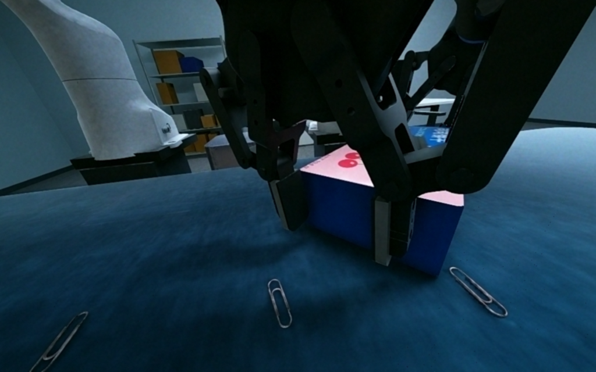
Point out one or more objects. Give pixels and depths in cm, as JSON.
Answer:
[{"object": "paperclip", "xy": [470, 290], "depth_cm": 9.8}]

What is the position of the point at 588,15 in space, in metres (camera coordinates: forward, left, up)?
(0.032, -0.050, 0.029)

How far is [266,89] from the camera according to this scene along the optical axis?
76 millimetres

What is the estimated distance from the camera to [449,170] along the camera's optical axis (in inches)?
2.13

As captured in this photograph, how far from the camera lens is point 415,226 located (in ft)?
0.336

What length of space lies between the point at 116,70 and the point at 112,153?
0.155 m

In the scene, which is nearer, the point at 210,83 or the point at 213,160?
the point at 210,83

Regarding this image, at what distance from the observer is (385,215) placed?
7.5 cm

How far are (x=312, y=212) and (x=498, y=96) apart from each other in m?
0.118

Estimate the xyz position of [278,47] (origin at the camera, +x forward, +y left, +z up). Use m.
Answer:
(0.069, 0.007, 0.051)

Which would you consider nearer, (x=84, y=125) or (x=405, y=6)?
(x=405, y=6)

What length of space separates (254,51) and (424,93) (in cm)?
27.1

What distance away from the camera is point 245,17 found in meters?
0.073

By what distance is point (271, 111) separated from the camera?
84mm

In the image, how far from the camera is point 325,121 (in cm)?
7.3

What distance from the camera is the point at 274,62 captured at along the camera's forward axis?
0.073 m

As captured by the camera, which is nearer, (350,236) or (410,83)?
(350,236)

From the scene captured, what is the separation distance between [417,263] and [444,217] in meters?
0.036
